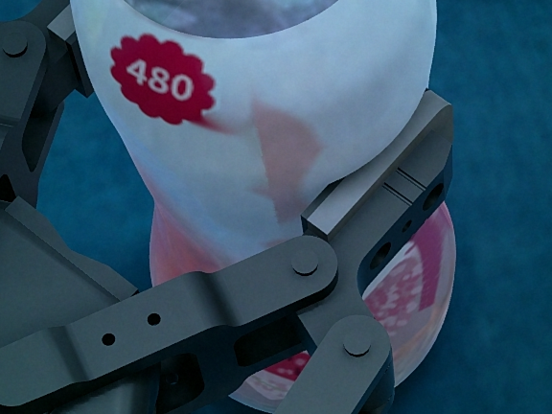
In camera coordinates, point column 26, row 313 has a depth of 44.9 cm.
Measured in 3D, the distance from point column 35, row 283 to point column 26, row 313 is 0.6 cm.
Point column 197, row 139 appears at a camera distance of 43.7 cm.
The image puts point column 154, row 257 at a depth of 53.7 cm.
